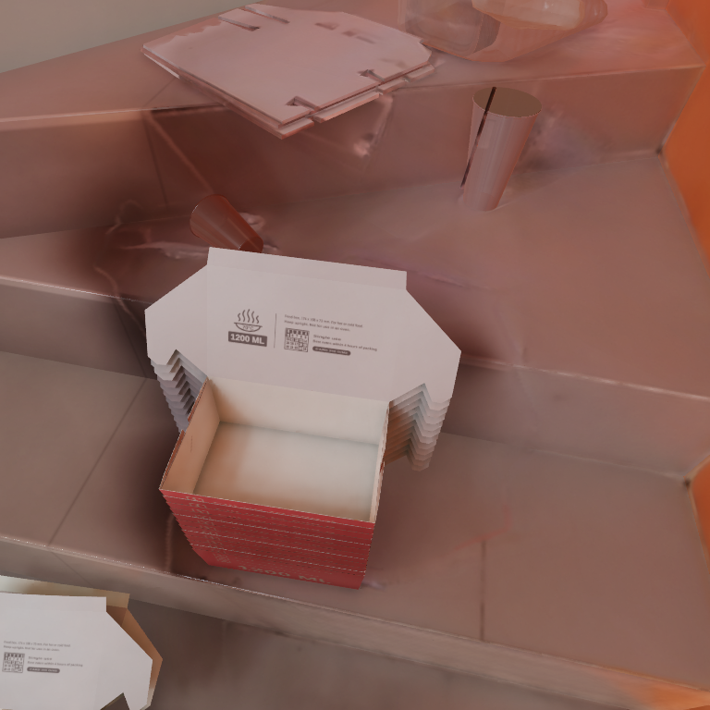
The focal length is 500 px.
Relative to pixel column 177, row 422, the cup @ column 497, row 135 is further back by 4.1 inches.
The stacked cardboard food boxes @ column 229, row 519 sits 16.9 inches from the camera.
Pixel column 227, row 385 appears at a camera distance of 19.1 inches.
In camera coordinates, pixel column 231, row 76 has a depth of 25.2 inches.
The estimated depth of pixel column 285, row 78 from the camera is 25.4 inches.
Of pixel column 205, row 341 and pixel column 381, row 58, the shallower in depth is pixel column 205, row 341.
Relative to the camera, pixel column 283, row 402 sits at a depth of 19.3 inches.
